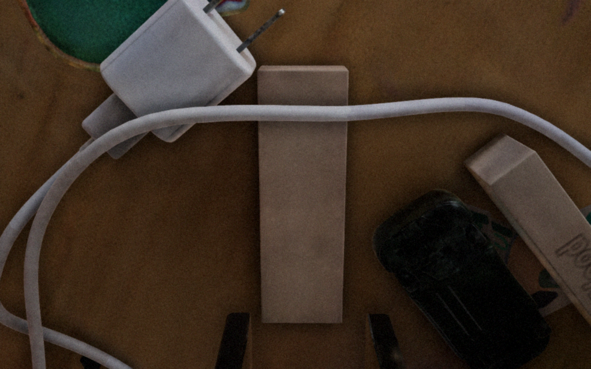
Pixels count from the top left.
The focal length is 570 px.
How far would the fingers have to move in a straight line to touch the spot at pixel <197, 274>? 4.1 centimeters.
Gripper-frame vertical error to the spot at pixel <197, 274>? 1.3 centimeters up.
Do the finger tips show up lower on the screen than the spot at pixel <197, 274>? Yes.
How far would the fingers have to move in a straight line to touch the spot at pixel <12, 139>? 10.7 centimeters.
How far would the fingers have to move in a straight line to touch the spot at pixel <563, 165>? 9.3 centimeters.
